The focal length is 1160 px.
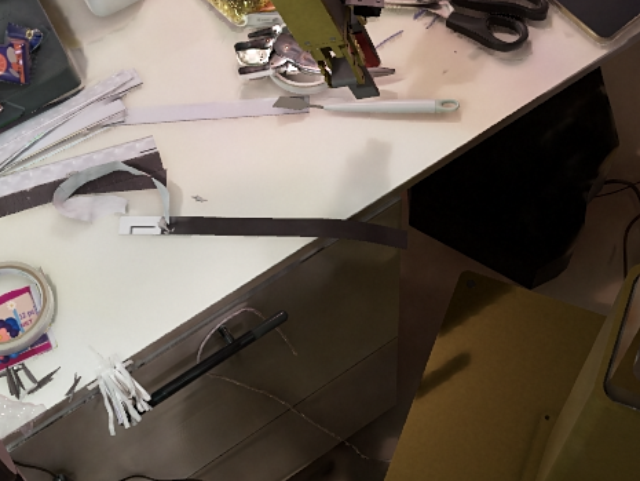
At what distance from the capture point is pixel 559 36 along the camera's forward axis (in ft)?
3.982

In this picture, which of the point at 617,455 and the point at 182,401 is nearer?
the point at 617,455

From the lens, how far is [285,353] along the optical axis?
1.312m

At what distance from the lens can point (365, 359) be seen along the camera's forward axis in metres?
1.507

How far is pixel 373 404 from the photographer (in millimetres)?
1699

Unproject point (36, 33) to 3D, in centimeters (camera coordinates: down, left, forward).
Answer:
(-21.2, 29.1, 117.7)

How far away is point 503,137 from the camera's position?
186.7 centimetres

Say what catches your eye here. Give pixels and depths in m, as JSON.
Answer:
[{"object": "long pale strip", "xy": [267, 104], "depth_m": 1.190}, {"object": "candy packets", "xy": [11, 57], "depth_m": 1.161}, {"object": "craft scraper", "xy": [439, 108], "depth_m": 1.167}, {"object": "white paper scraps", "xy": [117, 394], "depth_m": 1.059}]

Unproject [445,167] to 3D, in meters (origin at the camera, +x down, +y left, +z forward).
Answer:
(-0.117, -0.201, 1.870)

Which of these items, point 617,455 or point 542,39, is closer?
point 617,455

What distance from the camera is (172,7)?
4.103ft

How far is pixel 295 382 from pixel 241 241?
1.103 feet

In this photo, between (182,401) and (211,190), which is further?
(182,401)

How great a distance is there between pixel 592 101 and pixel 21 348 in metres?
1.097

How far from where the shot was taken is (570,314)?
1.593 meters

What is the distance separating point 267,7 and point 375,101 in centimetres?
16.6

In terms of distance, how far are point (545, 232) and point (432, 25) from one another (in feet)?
2.211

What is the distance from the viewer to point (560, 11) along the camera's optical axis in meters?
1.222
